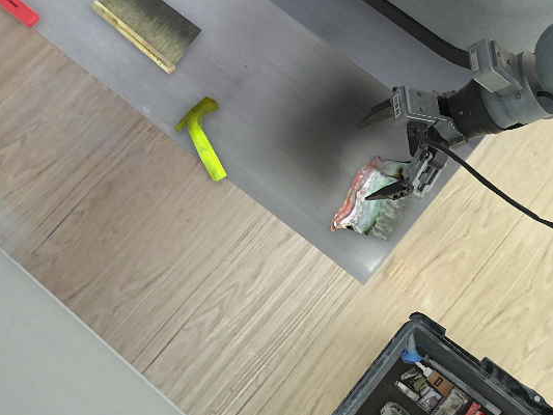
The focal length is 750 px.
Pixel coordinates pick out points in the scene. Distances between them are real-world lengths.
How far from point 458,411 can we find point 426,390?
0.178 ft

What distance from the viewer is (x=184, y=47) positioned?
1329mm

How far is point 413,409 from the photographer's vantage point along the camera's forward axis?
43.73 inches

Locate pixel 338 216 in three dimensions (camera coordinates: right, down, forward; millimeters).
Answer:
(102, 14, 1219)

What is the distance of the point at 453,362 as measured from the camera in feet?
3.472

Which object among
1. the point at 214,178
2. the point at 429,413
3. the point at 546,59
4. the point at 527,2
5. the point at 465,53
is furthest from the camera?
the point at 214,178

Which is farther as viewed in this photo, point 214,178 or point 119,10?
point 119,10

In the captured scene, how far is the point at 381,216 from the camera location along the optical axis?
120.9 centimetres

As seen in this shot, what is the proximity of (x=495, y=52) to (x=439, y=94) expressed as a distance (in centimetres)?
10.6

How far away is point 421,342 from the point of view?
3.629 feet

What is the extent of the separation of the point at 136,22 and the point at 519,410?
0.907m

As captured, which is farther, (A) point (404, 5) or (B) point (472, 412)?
(A) point (404, 5)

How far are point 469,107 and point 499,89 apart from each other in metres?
0.047

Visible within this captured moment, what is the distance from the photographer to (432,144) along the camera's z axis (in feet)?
2.615

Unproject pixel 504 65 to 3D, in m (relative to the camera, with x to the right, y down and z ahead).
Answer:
(0.231, -0.143, 0.749)

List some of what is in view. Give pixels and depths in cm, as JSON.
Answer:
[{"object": "wide scraper", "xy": [153, 19], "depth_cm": 135.0}, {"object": "red utility knife", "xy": [2, 0], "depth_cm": 137.9}]

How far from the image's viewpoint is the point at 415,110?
81.4 cm

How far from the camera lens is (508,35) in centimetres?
109.3
